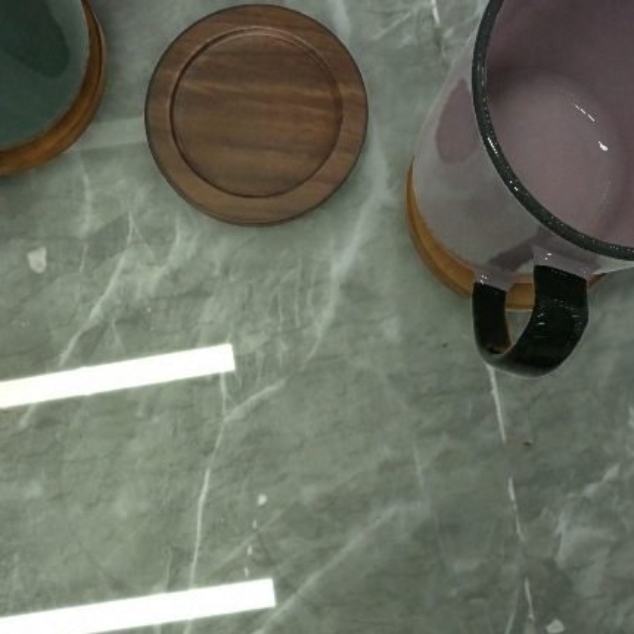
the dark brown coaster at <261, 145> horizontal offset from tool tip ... left 11 mm
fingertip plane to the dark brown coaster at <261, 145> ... 183 mm
